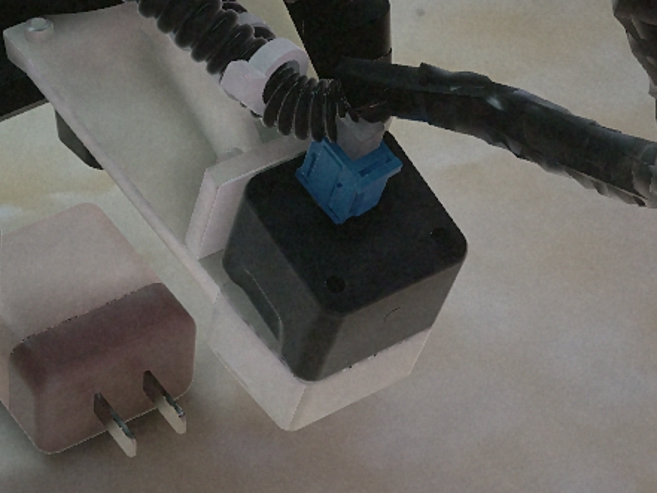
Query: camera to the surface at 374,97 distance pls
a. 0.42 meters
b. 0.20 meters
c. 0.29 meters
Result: a.
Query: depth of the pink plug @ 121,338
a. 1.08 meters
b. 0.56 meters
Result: b.
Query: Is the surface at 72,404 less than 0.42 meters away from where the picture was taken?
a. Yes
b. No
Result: b.
